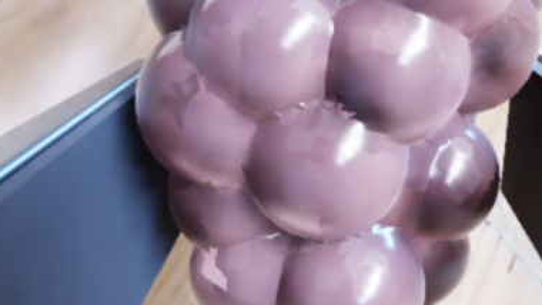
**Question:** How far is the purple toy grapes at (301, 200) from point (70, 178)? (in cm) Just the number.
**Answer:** 2.5

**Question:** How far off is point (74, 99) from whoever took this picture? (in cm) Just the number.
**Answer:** 7.3

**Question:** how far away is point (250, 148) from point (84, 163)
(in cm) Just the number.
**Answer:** 1.9

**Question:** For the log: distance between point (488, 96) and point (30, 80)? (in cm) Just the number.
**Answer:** 17.3

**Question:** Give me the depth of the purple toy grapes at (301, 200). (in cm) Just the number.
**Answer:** 5.5

